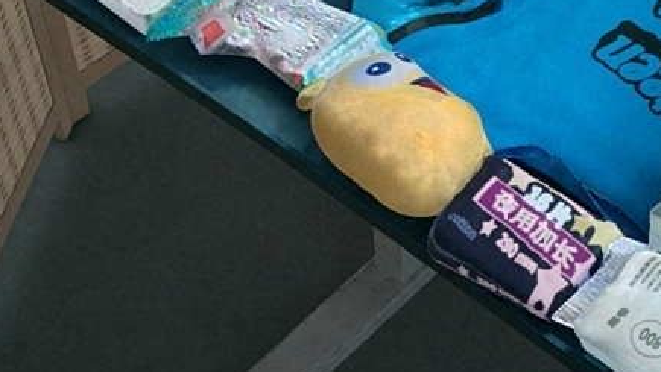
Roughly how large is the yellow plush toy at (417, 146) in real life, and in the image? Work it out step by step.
Actual size ≈ 15.2 cm
Edges: (331, 77), (464, 185)
Apparent size = √((464 - 331)² + (185 - 77)²) = 171 px
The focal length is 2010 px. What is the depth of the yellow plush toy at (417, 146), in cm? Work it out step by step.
Depth = focal length · actual size / apparent size = 2010 · 15.2 / 171 = 178.7 cm
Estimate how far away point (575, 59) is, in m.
1.842
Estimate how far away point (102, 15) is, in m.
1.902
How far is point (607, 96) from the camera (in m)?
1.816
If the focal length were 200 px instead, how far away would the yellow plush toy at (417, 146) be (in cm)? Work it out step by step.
Depth = focal length · actual size / apparent size = 200 · 15.2 / 171 = 17.8 cm
